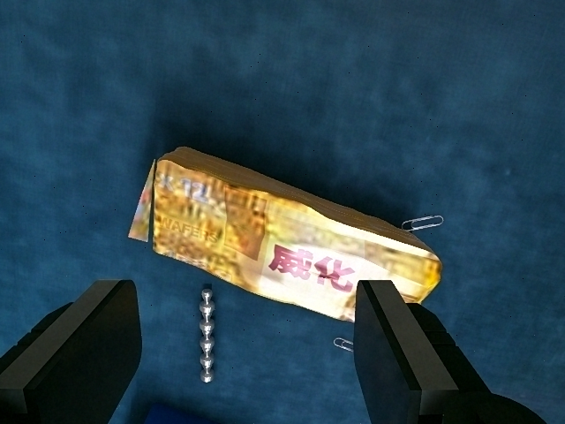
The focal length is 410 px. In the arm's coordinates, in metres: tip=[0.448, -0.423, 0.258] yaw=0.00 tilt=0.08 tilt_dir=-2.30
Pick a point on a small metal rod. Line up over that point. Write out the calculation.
Small metal rod: pixel (207, 326)
Where the gripper would land: (285, 153)
Error right in the image ~ -0.056 m
Error up in the image ~ -0.127 m
Image right, in the arm's axes = (cos(yaw), sin(yaw)) = (cos(0.00), sin(0.00)) = (1.000, 0.000)
Image up, in the arm's axes = (-sin(yaw), cos(yaw)) = (0.000, 1.000)
Move = error right * image right + error up * image up = -0.056 * (1.000, 0.000) + (-0.127) * (0.000, 1.000) = (-0.056, -0.127) m
Goal = tip + move = (0.448, -0.423) + (-0.056, -0.127) = (0.392, -0.550) m
Distance to move = sqrt((-0.056)**2 + (-0.127)**2) = 0.139 m
Lined up before the move (within 0.02 m)? 0.139 >= 0.02, so no
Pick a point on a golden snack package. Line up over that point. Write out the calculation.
Golden snack package: pixel (316, 265)
Where the gripper would land: (285, 153)
Error right in the image ~ 0.021 m
Error up in the image ~ -0.055 m
Image right, in the arm's axes = (cos(yaw), sin(yaw)) = (cos(0.00), sin(0.00)) = (1.000, 0.000)
Image up, in the arm's axes = (-sin(yaw), cos(yaw)) = (0.000, 1.000)
Move = error right * image right + error up * image up = 0.021 * (1.000, 0.000) + (-0.055) * (0.000, 1.000) = (0.021, -0.055) m
Goal = tip + move = (0.448, -0.423) + (0.021, -0.055) = (0.469, -0.478) m
Distance to move = sqrt(0.021**2 + (-0.055)**2) = 0.059 m
Lined up before the move (within 0.02 m)? 0.059 >= 0.02, so no
